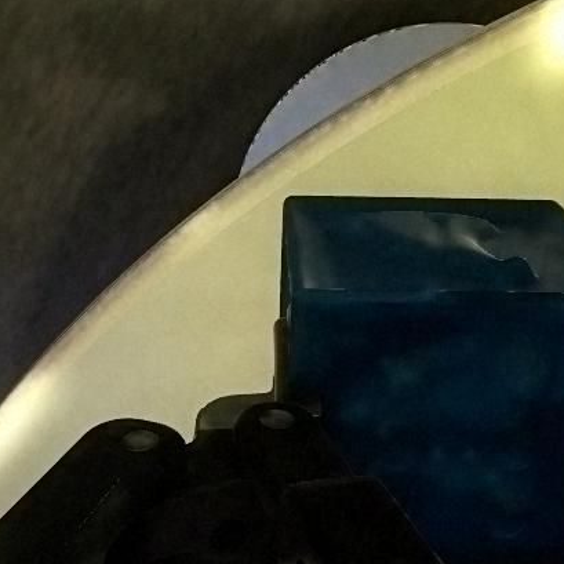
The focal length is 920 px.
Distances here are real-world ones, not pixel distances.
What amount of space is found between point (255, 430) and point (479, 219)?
0.069 m

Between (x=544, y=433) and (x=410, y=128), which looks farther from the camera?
(x=410, y=128)

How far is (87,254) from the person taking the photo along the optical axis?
1.388 metres

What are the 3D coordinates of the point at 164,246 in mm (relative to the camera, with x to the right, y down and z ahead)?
(-34, -10, 265)

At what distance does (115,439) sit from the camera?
12.0cm

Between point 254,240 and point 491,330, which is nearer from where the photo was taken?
point 491,330

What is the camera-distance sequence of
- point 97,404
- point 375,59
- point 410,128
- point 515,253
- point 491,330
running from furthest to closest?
1. point 375,59
2. point 97,404
3. point 410,128
4. point 515,253
5. point 491,330

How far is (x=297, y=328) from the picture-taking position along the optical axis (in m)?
0.132

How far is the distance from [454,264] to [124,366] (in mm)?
153

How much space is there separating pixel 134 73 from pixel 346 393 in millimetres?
1213

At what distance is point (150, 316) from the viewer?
27.2 cm

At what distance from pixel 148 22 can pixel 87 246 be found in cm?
34.2

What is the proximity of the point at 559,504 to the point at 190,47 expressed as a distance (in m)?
1.203

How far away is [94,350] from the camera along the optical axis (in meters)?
0.276

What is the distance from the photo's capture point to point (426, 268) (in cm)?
14.9

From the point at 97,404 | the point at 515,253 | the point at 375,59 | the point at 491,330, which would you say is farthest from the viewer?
the point at 375,59

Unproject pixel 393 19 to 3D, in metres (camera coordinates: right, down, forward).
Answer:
(0.154, -0.361, 1.275)

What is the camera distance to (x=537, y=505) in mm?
147

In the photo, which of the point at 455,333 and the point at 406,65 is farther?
the point at 406,65

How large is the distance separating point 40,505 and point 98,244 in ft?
4.277

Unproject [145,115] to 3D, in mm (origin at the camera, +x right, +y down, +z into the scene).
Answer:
(-195, -238, 1314)

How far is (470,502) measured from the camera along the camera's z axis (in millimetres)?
147

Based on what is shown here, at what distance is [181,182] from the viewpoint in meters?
1.351
